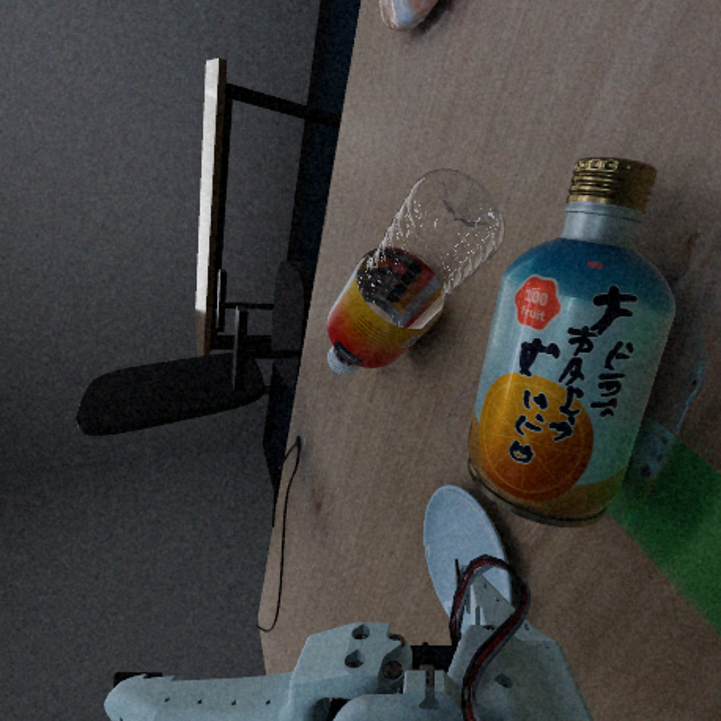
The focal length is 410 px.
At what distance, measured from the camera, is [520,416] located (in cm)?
14.2

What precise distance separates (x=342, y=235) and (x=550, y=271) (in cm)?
38.1

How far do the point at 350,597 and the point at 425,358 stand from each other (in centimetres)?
31.0

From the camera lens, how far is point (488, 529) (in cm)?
24.7

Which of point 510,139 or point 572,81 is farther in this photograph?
point 510,139

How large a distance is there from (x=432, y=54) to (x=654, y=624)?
1.237 feet

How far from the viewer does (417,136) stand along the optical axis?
0.318m

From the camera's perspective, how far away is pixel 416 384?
1.095 feet

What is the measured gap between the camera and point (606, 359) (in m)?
0.122

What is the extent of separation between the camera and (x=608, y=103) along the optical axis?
0.162 metres

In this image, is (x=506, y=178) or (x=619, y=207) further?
(x=506, y=178)

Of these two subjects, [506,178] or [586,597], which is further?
[506,178]

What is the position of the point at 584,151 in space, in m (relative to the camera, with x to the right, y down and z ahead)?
(0.112, -0.102, 0.175)

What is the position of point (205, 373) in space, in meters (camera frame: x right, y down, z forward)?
(-0.541, 0.035, 1.721)

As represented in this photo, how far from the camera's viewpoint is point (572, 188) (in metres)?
0.134

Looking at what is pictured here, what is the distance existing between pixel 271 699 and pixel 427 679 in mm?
43

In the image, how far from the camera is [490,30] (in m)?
0.232
